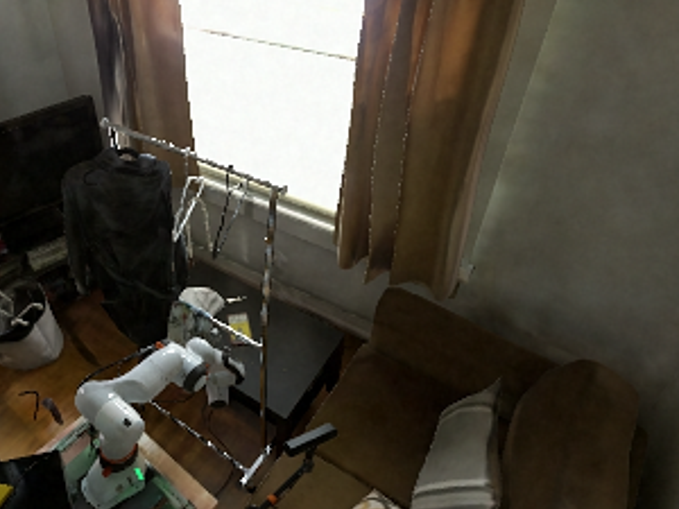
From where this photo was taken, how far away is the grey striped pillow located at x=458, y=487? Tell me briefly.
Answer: The distance between the lens and the grey striped pillow located at x=458, y=487 is 2.15 m.
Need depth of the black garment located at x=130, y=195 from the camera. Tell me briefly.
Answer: From the viewpoint of this photo, the black garment located at x=130, y=195 is 2.00 m away.
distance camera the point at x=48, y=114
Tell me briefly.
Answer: The point at x=48, y=114 is at a depth of 2.67 m.
